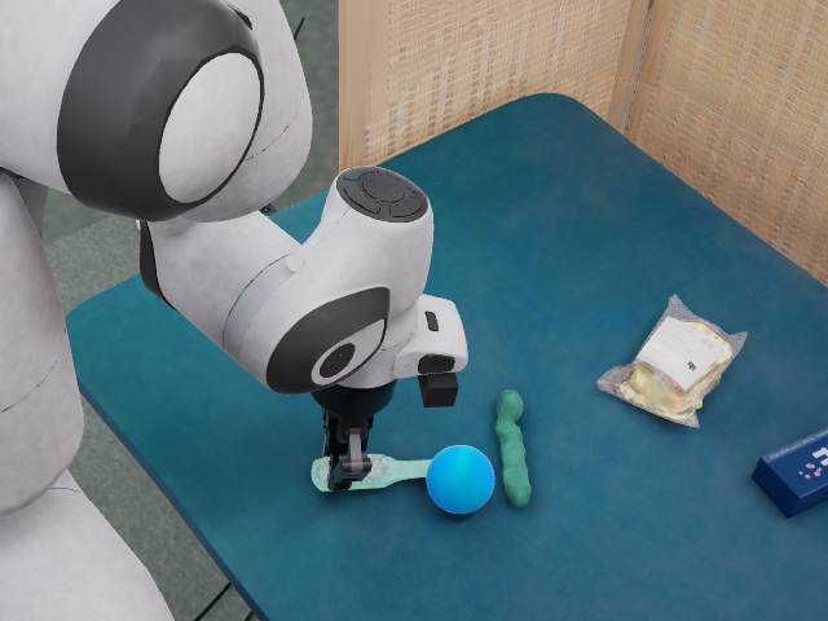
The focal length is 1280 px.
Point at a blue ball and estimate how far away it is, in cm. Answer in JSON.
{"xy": [468, 479], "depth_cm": 113.5}
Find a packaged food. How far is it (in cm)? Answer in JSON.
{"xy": [685, 360], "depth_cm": 122.5}
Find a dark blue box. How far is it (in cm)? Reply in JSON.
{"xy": [806, 468], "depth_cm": 118.2}
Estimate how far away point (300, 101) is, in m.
0.698
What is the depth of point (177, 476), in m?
1.191
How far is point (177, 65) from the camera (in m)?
0.500
